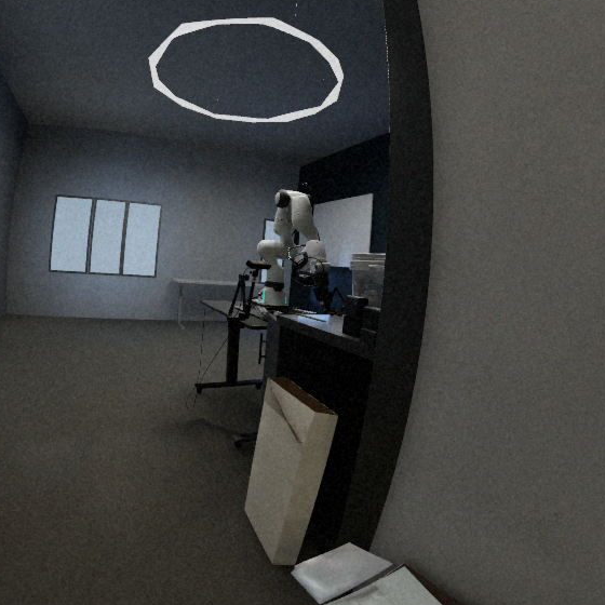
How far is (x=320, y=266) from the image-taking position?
1.446 metres

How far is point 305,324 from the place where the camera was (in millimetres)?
1103

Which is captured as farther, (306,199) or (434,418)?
(306,199)

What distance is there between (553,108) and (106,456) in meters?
2.081

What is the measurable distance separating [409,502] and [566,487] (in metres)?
0.347

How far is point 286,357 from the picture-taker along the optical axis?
123.4 cm

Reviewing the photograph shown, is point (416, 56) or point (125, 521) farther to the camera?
point (125, 521)

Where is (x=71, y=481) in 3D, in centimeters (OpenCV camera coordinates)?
(-104.6, 85.3, 106.5)

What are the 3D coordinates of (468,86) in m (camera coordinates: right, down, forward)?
(0.335, -0.414, 0.476)

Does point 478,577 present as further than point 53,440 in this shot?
No

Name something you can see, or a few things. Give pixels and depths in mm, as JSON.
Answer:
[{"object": "cardboard box", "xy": [305, 448], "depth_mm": 891}]

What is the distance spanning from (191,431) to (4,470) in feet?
3.785

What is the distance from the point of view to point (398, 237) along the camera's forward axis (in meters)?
0.654

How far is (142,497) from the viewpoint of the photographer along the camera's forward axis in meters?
1.128

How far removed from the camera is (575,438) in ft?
1.098

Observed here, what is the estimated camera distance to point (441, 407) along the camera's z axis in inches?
21.92

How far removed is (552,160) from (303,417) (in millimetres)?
890

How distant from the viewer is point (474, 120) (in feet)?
1.573
